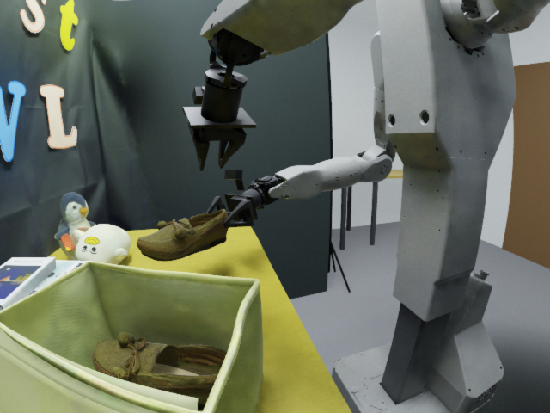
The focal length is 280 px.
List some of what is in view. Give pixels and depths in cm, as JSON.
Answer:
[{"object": "brown shoe", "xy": [182, 236], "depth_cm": 54.3}, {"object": "white plush duck", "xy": [113, 243], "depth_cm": 67.5}]

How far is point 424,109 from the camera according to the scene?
492 mm

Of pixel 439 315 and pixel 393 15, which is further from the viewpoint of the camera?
pixel 439 315

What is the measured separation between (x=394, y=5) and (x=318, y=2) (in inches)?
18.84

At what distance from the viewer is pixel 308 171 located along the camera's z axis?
80.7 centimetres

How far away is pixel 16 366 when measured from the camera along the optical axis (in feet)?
0.46

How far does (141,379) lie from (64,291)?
155 millimetres

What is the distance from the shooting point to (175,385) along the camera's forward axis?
0.838 ft

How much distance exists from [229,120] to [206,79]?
0.07 m

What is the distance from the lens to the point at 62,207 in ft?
2.16

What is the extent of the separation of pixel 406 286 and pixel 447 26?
666 mm

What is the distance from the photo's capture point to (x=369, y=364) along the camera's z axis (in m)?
0.92

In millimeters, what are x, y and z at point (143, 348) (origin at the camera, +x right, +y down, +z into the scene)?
(-174, 186, 301)

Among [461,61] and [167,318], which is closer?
[167,318]

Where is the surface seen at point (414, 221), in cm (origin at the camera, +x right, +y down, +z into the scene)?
(35.8, 3.9, 64.5)

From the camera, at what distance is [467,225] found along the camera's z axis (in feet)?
1.80

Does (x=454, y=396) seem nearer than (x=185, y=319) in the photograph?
No

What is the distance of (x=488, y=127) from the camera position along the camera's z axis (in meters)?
0.51
